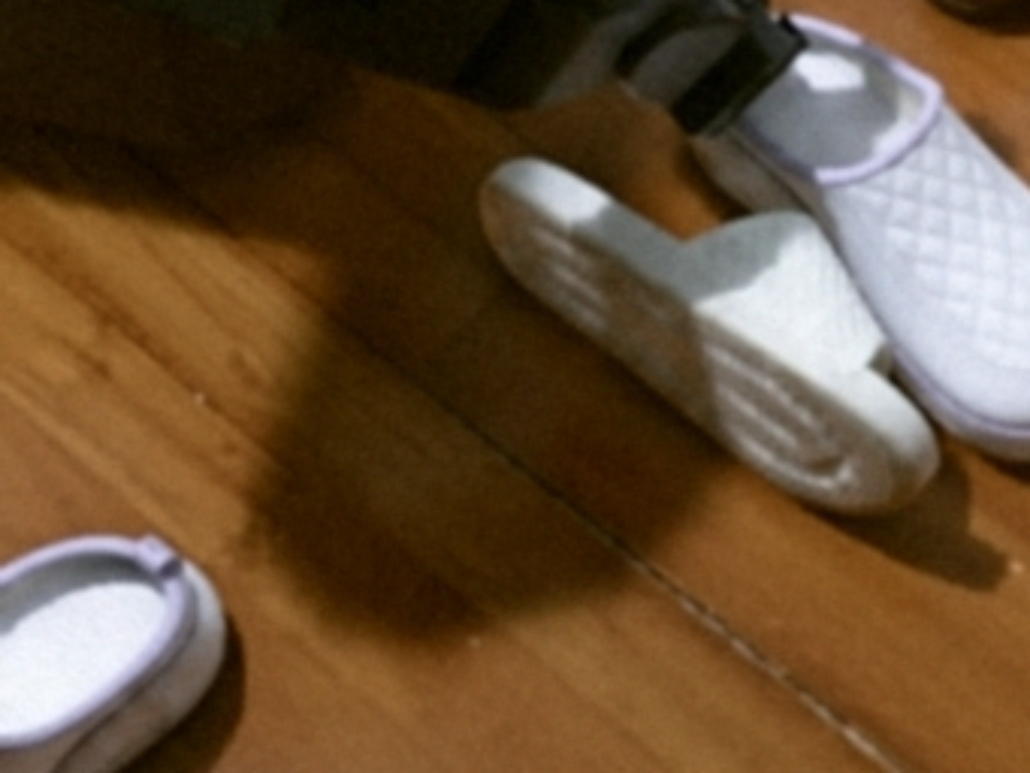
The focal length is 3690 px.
longest extent of the cream slide seen at column 747, row 354:
0.23 meters
depth reading for the cream slide seen at column 747, row 354:
1.65 meters
